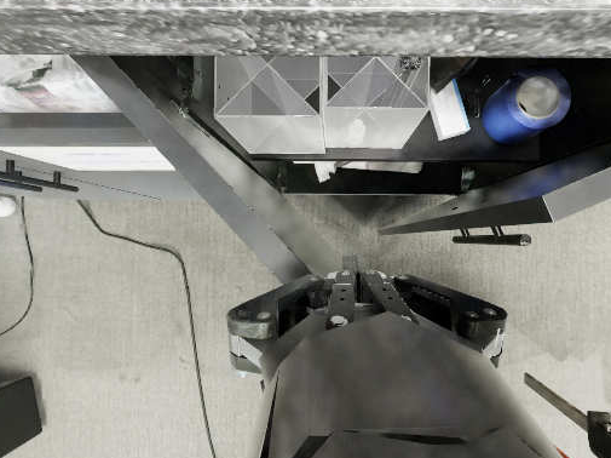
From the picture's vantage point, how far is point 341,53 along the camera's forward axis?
0.556 ft

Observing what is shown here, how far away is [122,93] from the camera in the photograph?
19.2cm

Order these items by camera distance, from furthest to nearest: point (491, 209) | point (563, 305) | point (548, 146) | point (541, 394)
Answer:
point (563, 305)
point (548, 146)
point (541, 394)
point (491, 209)

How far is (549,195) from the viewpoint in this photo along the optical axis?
0.507ft

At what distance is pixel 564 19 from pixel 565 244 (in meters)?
1.15

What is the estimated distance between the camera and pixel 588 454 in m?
0.83

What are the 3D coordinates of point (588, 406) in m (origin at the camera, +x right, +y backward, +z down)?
(1.066, -0.837, 0.668)

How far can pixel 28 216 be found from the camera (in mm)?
1142

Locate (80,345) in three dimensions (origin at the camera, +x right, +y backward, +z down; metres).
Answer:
(-0.838, -1.092, 0.451)

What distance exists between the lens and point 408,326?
6.1cm

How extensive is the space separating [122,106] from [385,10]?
0.575 ft

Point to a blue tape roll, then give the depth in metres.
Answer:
(552, 92), 0.410 metres

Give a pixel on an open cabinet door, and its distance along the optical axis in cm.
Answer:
(238, 209), 17.9 cm

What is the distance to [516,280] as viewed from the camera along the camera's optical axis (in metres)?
0.89

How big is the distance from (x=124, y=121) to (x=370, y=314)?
0.38 meters

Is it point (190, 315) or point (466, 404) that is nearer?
point (466, 404)

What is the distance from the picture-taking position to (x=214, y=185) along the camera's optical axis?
0.18 metres

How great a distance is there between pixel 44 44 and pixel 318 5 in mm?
175

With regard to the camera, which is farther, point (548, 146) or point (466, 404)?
point (548, 146)
